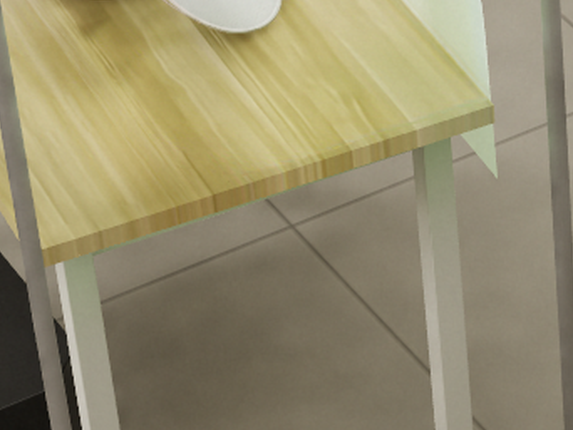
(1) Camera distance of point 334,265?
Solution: Depth: 4.88 m.
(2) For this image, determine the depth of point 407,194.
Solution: Estimated at 5.00 m.
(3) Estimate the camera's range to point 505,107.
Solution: I'd say 5.15 m.
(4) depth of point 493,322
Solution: Roughly 4.75 m from the viewpoint.
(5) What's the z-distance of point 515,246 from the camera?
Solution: I'd say 4.88 m.
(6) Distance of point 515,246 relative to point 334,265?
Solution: I'd say 0.26 m.
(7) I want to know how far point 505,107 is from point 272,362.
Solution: Close to 0.65 m.
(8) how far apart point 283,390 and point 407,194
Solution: It comes to 0.46 m.
